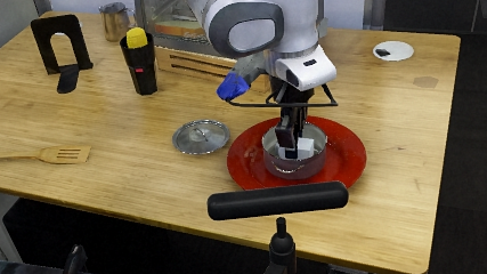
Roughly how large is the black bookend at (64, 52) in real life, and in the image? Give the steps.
Real size: about 17.5 cm
Edges: (52, 17), (76, 87)
Size in pixels = sqrt((76 - 52)^2 + (87 - 17)^2) = 74 px
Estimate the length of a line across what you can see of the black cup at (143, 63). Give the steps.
Real size: about 6.2 cm
Edges: (127, 67), (154, 62)
Size in pixels = sqrt((154 - 127)^2 + (67 - 62)^2) = 27 px
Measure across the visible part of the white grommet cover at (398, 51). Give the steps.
Real size: about 9.2 cm
Edges: (372, 51), (413, 51)
Size in pixels = 413 - 372 = 41 px
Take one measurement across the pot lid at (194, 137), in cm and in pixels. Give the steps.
Real size: about 11.9 cm
Edges: (172, 137), (228, 137)
Size in pixels = 228 - 172 = 56 px
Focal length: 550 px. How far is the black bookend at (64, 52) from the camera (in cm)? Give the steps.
Depth = focal length * real size / size in pixels = 550 * 17.5 / 74 = 130.1 cm
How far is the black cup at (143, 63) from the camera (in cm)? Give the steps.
Depth = focal length * real size / size in pixels = 550 * 6.2 / 27 = 126.3 cm
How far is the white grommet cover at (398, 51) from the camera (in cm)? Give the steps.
Depth = focal length * real size / size in pixels = 550 * 9.2 / 41 = 123.4 cm
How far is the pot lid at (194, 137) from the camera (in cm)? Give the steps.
Depth = focal length * real size / size in pixels = 550 * 11.9 / 56 = 116.9 cm
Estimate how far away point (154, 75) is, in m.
1.285
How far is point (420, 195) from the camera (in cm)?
95.2
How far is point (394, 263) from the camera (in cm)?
85.3
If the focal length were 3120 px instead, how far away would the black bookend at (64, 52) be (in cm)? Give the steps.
Depth = focal length * real size / size in pixels = 3120 * 17.5 / 74 = 737.8 cm
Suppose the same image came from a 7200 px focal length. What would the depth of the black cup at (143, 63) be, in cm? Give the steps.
Depth = focal length * real size / size in pixels = 7200 * 6.2 / 27 = 1653.3 cm
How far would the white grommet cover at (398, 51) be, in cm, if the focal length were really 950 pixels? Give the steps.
Depth = focal length * real size / size in pixels = 950 * 9.2 / 41 = 213.2 cm
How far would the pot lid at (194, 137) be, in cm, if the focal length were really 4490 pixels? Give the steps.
Depth = focal length * real size / size in pixels = 4490 * 11.9 / 56 = 954.1 cm
